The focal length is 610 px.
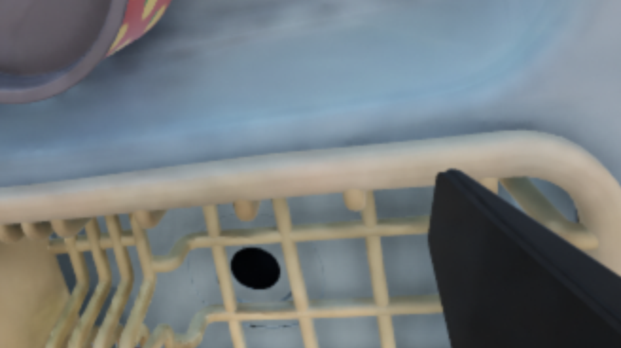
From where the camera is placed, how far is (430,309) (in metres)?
0.215

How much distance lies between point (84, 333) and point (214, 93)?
89mm

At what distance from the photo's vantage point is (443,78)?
5.65 inches

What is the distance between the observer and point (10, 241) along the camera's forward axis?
15.2 cm

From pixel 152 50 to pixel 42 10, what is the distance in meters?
0.052

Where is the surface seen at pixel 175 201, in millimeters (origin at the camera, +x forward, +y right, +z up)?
(142, -32, -7)

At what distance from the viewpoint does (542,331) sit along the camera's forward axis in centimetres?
7.2

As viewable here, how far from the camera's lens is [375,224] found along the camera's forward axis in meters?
0.204

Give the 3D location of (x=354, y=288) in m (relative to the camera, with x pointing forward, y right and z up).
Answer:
(0.222, 0.013, -0.037)

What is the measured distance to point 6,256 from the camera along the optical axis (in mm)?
181

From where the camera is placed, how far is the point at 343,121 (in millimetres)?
141

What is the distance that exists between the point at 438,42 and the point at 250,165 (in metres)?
0.057

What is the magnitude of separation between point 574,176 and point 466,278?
6.0 centimetres

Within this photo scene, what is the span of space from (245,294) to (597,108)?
0.135 meters

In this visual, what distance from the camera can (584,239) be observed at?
14.2 centimetres

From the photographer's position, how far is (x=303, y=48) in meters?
0.171

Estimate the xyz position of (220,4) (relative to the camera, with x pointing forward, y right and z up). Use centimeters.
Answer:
(18.4, -2.8, 5.2)
